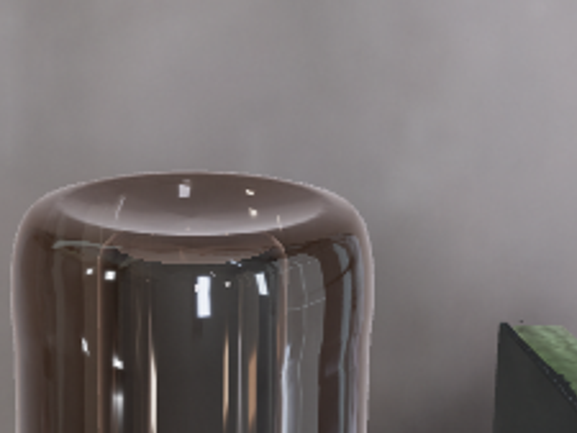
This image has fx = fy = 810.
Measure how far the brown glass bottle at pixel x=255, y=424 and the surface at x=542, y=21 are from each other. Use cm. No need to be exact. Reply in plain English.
Around 9 cm, point to point.
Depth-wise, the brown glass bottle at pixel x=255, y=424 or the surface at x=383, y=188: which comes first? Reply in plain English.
That's the brown glass bottle at pixel x=255, y=424.
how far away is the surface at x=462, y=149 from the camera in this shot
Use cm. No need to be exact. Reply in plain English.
The camera is 15 cm from the surface at x=462, y=149.
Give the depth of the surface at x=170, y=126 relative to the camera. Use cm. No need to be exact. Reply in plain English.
Close to 14 cm.
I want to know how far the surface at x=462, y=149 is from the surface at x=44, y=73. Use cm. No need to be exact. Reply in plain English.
They're about 8 cm apart.
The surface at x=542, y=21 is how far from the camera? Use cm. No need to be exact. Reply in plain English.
Around 14 cm.
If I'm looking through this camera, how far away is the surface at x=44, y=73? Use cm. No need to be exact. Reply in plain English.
Its depth is about 14 cm.
